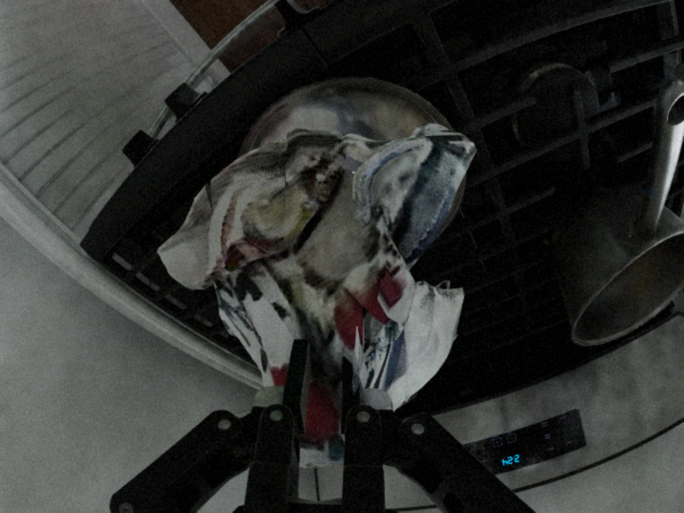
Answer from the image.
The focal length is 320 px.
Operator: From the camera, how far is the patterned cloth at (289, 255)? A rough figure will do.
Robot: Looks like 16 centimeters.
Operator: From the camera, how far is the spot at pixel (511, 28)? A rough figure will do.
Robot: Looks like 21 centimeters.
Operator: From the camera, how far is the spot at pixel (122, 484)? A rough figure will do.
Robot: Looks like 30 centimeters.
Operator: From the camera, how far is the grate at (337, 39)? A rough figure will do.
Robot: Looks like 18 centimeters.
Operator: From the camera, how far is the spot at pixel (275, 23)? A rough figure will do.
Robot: Looks like 87 centimeters.
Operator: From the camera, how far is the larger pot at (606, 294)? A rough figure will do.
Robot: Looks like 33 centimeters.
